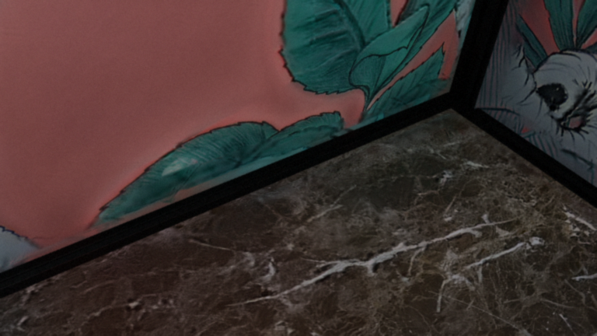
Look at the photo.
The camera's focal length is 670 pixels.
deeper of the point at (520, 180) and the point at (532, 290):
The point at (520, 180)
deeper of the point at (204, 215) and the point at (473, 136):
The point at (473, 136)
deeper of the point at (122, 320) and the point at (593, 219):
The point at (593, 219)
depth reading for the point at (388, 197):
74.1 cm
